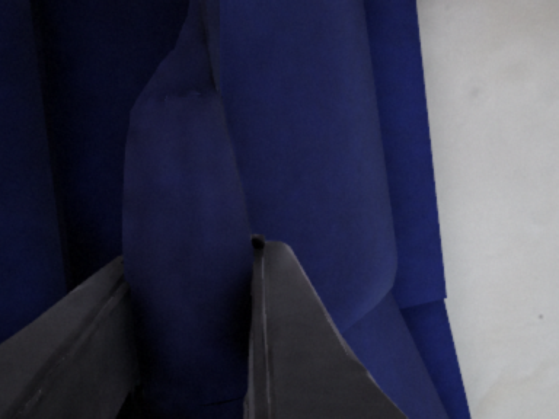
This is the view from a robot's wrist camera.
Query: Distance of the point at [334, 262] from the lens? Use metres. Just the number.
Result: 0.137
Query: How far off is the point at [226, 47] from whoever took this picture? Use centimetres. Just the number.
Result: 11.5
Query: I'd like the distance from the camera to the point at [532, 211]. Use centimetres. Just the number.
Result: 19.7
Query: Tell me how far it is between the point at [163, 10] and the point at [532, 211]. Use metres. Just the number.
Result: 0.095
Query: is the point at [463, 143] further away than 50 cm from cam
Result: no
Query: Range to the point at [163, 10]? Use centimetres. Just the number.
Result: 15.2
